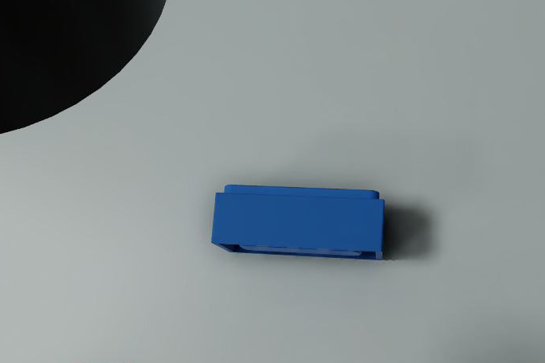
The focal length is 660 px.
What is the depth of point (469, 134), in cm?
13.6
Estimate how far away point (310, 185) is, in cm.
13.9
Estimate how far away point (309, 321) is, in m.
0.135
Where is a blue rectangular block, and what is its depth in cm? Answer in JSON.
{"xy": [248, 228], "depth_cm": 12.3}
